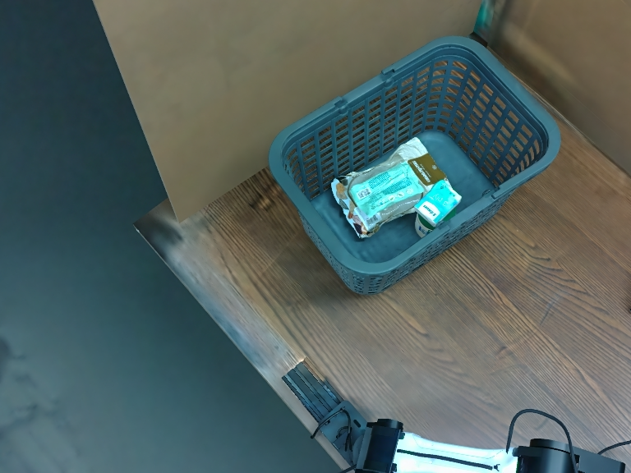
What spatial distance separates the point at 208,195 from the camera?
1.44 m

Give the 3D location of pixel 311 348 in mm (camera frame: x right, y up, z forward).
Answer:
(-7, -207, 1354)

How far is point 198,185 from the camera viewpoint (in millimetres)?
1387

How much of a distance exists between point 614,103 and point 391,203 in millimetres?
465

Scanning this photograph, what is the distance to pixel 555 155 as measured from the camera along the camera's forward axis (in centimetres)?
118.9

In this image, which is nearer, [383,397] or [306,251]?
[383,397]

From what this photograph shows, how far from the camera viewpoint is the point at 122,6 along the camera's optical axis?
91.1 centimetres

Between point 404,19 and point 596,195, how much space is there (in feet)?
1.71

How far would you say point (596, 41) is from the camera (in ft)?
4.35

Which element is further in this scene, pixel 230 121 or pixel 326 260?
pixel 326 260

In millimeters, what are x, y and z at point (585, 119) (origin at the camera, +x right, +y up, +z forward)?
(550, 239, 1494)

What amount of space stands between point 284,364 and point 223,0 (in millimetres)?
652

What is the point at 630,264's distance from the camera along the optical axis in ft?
4.63

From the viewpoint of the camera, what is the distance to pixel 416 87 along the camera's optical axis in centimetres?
133.7

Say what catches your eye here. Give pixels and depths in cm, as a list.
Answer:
- grey plastic basket [370,264]: 111.7 cm

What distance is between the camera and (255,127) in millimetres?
1354

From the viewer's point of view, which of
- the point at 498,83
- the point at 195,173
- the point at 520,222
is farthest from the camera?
the point at 520,222

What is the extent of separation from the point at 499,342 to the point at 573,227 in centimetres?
28.6
